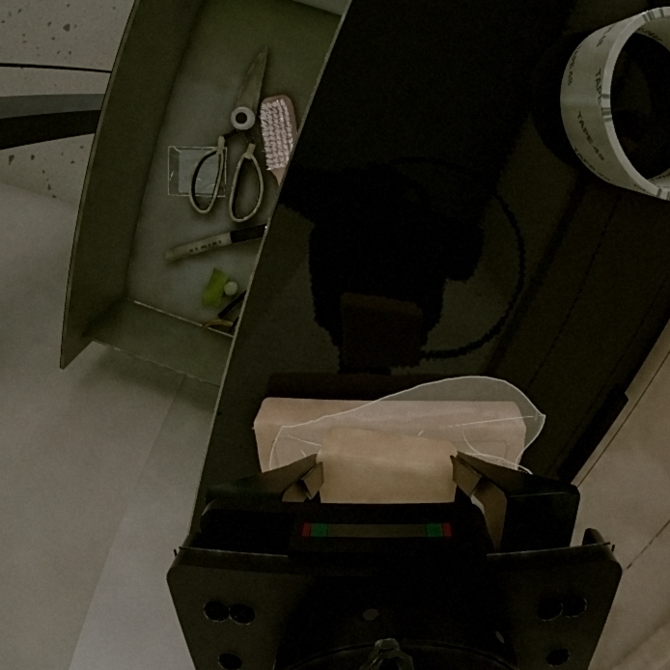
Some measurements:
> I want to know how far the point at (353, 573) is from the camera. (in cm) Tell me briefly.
Looks like 9.7 cm.
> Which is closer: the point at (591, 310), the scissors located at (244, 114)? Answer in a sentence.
The point at (591, 310) sits closer.
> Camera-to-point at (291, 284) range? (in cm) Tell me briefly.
23.7 cm, roughly.
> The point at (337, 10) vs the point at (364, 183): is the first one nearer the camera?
no
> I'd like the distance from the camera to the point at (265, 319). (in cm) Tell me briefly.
24.5 cm, roughly.
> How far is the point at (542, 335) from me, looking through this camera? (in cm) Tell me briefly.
23.9 cm.
